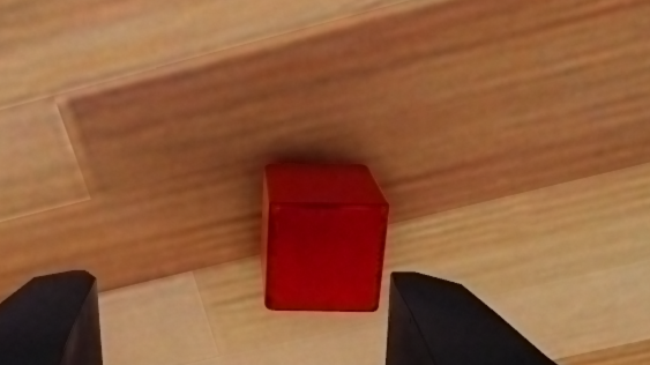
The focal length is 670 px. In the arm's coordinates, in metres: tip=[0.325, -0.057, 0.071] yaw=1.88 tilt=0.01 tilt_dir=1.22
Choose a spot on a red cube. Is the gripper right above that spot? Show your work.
Red cube: pixel (316, 270)
Where the gripper would land: (236, 178)
Gap right in the picture ≈ 0.019 m
Gap up in the picture ≈ -0.012 m
Picture right, in the arm's axes = (cos(yaw), sin(yaw)) = (cos(1.88), sin(1.88)) = (-0.304, 0.953)
Picture up, in the arm's axes = (-sin(yaw), cos(yaw)) = (-0.953, -0.304)
Move = gap right × picture right + gap up × picture up = 0.019 × (-0.304, 0.953) + (-0.012) × (-0.953, -0.304) = (0.006, 0.022) m
Target = tip + move = (0.325, -0.057) + (0.006, 0.022) = (0.331, -0.035) m
Distance to move = √(0.006² + 0.022²) = 0.023 m
Lined up (within 0.02 m)? 0.023 ≥ 0.02, so no
